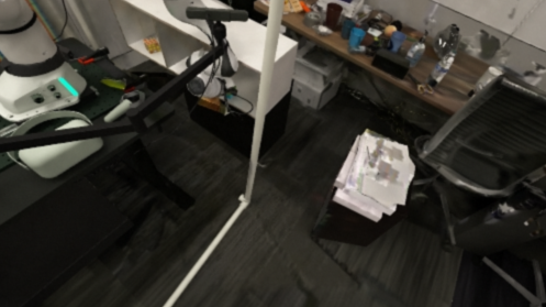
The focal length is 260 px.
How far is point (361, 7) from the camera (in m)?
1.633
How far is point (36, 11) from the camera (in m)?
1.378
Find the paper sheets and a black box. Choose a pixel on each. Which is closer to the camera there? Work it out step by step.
Paper sheets: pixel (394, 167), depth ~ 107.7 cm
Black box: pixel (397, 63), depth ~ 128.7 cm
Depths: 107.7 < 128.7
Closer to the camera: paper sheets
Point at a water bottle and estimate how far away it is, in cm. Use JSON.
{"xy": [445, 67], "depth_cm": 125.1}
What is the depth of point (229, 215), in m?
1.507
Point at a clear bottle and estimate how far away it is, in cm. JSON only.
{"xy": [418, 50], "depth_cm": 134.0}
